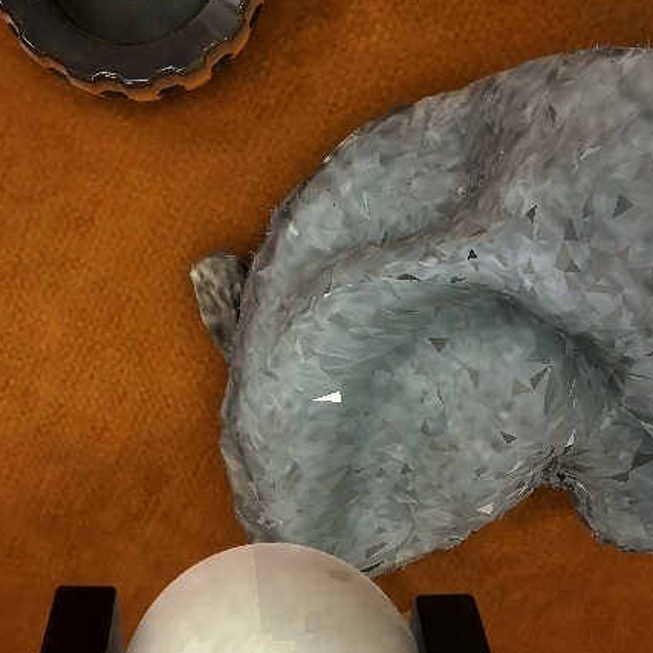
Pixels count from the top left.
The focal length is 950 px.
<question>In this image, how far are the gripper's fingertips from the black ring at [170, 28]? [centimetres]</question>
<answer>About 13.8 centimetres</answer>
